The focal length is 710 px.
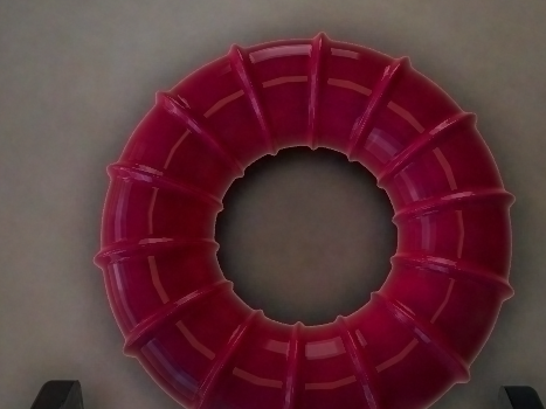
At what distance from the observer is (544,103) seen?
7.08 inches

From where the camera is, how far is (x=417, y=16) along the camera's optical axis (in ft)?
0.612

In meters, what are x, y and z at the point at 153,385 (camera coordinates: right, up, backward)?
(-0.028, -0.043, -0.172)

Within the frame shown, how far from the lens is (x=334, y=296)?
0.569ft

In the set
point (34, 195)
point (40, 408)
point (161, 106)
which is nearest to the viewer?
point (40, 408)

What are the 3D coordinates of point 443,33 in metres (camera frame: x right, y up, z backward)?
(0.046, 0.046, -0.185)

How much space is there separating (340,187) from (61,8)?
0.090 m

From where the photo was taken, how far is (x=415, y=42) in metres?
0.185

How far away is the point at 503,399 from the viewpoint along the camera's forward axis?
14.2 centimetres

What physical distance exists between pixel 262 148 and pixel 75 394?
66 mm

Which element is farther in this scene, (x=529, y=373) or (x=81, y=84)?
(x=81, y=84)

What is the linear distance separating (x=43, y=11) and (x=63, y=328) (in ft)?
0.279

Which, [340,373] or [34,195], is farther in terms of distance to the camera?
[34,195]

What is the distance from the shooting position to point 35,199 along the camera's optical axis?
0.182 metres

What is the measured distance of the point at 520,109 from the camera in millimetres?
180

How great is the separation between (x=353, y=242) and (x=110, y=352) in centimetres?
6.5

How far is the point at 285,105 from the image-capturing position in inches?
6.20
